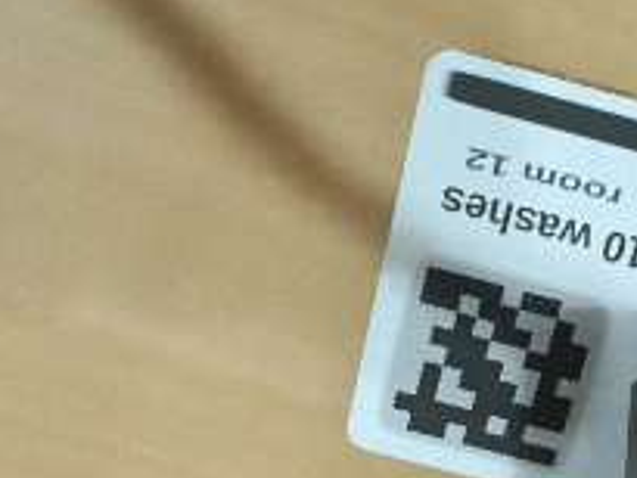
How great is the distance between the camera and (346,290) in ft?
0.617

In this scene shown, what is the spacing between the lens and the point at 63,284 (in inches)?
7.50

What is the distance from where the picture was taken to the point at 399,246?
7.20 inches

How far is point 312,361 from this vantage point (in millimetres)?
191

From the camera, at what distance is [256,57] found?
0.588 feet

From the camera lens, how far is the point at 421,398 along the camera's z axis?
18.9 cm

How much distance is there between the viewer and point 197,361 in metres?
0.193

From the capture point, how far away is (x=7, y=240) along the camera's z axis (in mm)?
189

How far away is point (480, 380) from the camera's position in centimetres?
18.8

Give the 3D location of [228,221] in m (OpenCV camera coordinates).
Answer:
(-0.011, -0.002, 0.186)

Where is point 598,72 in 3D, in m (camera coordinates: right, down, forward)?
(0.033, -0.020, 0.177)
